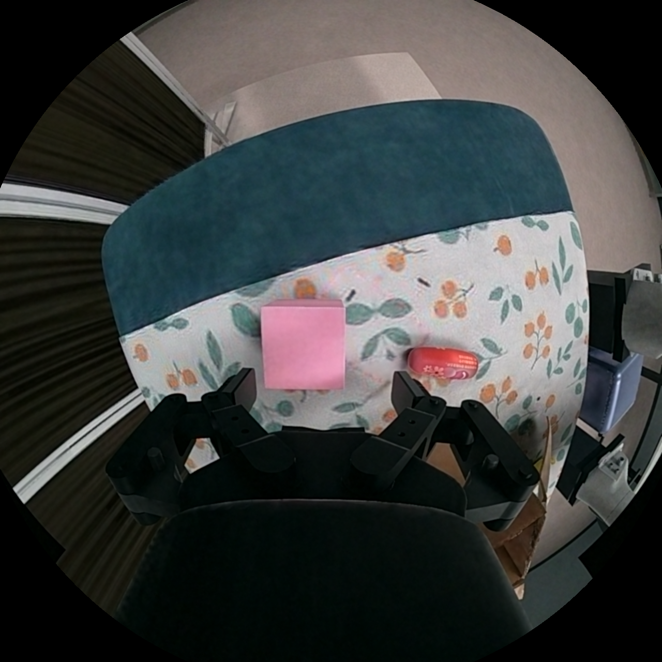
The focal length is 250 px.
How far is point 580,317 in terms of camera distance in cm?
25.0

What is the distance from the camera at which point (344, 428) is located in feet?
0.288

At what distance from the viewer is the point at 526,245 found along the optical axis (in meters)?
0.231

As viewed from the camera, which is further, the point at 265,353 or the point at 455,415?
the point at 265,353

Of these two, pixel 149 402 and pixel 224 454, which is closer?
pixel 224 454

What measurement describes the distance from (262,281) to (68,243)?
0.433m

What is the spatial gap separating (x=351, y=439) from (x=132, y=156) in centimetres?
68.4

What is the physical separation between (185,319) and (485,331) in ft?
1.157

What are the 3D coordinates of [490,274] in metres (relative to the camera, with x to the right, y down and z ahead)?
(0.183, -0.065, 0.241)

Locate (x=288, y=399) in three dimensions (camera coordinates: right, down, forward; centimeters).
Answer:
(-4.8, 7.9, 27.5)

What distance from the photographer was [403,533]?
0.022 meters

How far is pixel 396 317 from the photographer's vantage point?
0.831ft

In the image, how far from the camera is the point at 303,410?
10.95 inches

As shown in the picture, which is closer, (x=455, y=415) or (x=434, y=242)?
(x=455, y=415)

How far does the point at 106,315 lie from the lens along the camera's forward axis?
45.2cm

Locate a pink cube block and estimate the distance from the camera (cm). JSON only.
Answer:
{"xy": [294, 349], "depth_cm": 19.7}

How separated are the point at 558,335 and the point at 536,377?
72mm

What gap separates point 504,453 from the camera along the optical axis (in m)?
0.062
